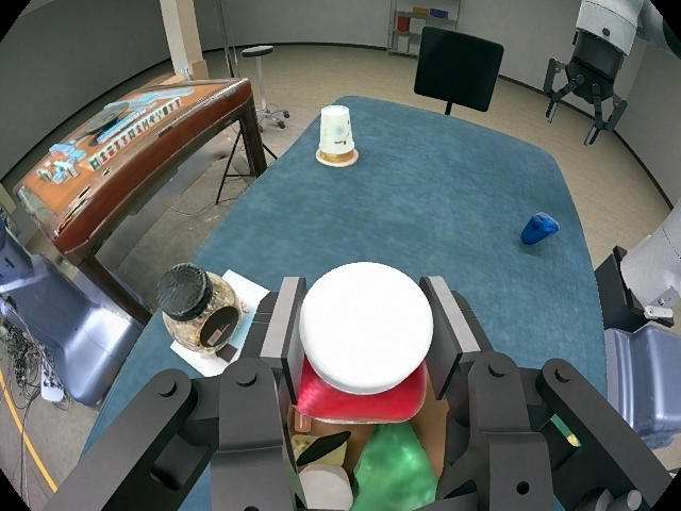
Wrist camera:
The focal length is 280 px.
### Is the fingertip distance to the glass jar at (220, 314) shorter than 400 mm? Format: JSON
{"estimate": true}

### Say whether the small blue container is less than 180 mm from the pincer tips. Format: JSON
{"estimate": false}

